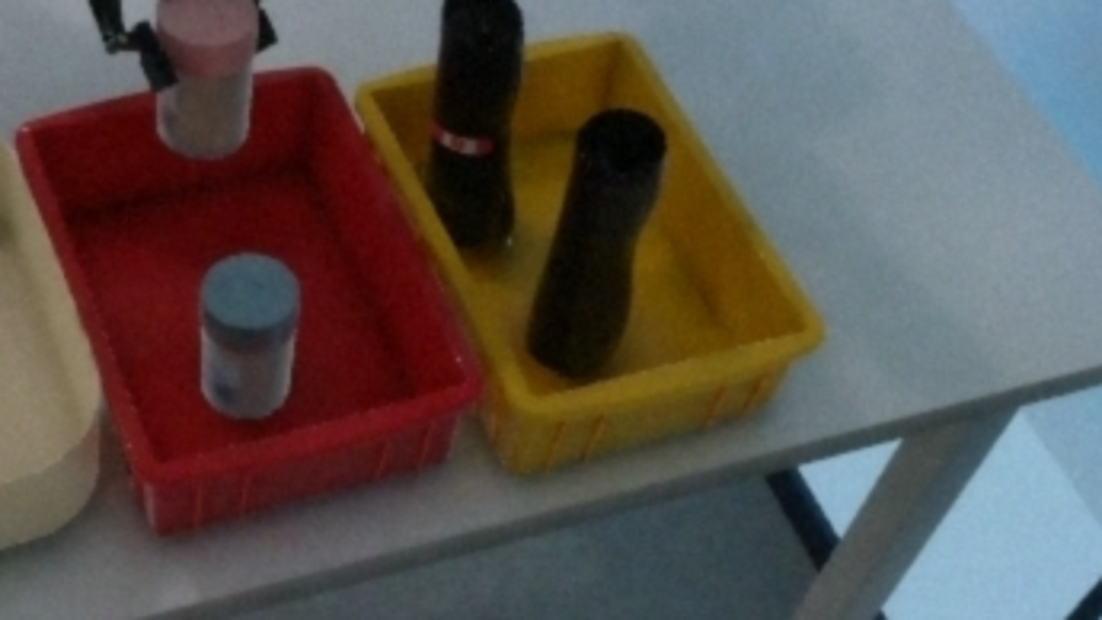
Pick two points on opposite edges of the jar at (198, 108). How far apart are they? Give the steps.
Actual span ≈ 4.6 cm
Edge pixels: (157, 108), (248, 108)
Span in the image = 248 − 157 = 91 px
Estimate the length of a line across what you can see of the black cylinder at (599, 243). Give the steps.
Actual span ≈ 4.3 cm
Edge pixels: (553, 232), (635, 252)
Span in the image = √((635 − 553)² + (252 − 232)²) = 84 px
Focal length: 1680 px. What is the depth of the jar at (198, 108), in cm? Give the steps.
Distance = focal length × actual span ÷ span in the image = 1680 × 4.6 ÷ 91 = 84.9 cm
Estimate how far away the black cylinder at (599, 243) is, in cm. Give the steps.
Distance = focal length × actual span ÷ span in the image = 1680 × 4.3 ÷ 84 = 86.0 cm
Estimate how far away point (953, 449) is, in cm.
112.6
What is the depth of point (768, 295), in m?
0.906
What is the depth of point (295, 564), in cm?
84.3
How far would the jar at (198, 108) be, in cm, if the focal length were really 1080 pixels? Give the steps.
Distance = focal length × actual span ÷ span in the image = 1080 × 4.6 ÷ 91 = 54.6 cm
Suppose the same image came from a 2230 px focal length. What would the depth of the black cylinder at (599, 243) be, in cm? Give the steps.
Distance = focal length × actual span ÷ span in the image = 2230 × 4.3 ÷ 84 = 114.2 cm
